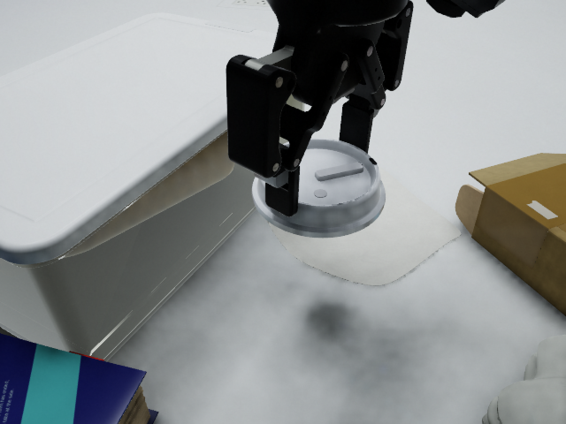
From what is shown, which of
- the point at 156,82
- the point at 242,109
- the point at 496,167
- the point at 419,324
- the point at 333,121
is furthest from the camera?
the point at 333,121

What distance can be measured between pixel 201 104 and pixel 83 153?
94 millimetres

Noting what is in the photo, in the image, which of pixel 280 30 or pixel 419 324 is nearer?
pixel 280 30

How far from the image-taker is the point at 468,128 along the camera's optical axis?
23.91 inches

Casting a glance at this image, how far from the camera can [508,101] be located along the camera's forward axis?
65.9 centimetres

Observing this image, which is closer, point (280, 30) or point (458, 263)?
point (280, 30)

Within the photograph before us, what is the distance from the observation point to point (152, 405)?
0.337 meters

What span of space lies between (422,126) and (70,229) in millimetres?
447

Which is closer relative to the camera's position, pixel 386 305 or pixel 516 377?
pixel 516 377

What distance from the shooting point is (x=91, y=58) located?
0.457m

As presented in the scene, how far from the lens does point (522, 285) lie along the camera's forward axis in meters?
0.414

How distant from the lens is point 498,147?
1.881ft

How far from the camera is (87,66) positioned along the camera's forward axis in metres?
0.444

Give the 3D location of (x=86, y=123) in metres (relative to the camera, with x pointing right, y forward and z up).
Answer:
(-0.137, 0.366, 0.062)

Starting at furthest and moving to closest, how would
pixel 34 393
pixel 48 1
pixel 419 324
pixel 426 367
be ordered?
pixel 48 1 → pixel 419 324 → pixel 426 367 → pixel 34 393

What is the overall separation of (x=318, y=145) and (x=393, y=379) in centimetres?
16.9

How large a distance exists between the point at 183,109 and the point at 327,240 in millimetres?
167

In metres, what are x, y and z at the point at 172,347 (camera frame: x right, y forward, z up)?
(-0.078, 0.372, -0.096)

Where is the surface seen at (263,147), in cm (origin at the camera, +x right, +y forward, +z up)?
(-0.9, 26.0, 3.2)

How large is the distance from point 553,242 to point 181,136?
272 mm

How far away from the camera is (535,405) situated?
11.58 inches

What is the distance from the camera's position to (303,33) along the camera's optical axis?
0.253m

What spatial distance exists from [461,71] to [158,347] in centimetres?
57.1
